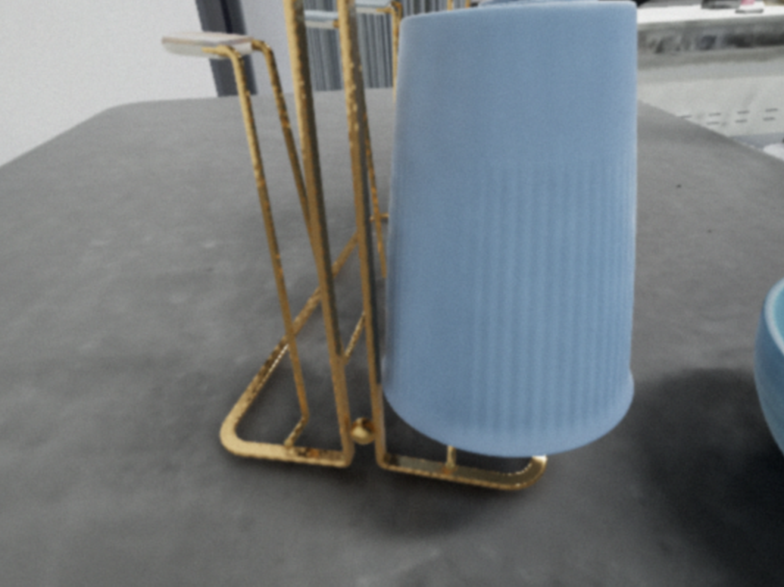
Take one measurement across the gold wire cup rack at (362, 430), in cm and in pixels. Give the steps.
Real span: about 15.2 cm
Edge pixels: (262, 41), (390, 470)
Span in pixels = sqrt((390 - 262)^2 + (470 - 41)^2) = 448 px
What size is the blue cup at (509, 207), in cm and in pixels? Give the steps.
Real span: about 10.8 cm
Edge pixels: (506, 457), (513, 4)
Span in pixels = sqrt((513 - 506)^2 + (457 - 4)^2) = 453 px
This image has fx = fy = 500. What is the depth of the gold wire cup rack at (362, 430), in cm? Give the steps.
Distance from the camera = focal length * real span / span in pixels = 500 * 15.2 / 448 = 17.0 cm
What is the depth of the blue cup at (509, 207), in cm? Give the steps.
Distance from the camera = focal length * real span / span in pixels = 500 * 10.8 / 453 = 11.9 cm
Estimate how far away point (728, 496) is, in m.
0.173
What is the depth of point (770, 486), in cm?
17.6
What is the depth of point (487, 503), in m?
0.175
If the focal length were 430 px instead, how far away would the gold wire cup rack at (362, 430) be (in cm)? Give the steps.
Distance from the camera = focal length * real span / span in pixels = 430 * 15.2 / 448 = 14.6 cm
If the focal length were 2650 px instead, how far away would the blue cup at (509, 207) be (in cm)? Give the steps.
Distance from the camera = focal length * real span / span in pixels = 2650 * 10.8 / 453 = 63.2 cm
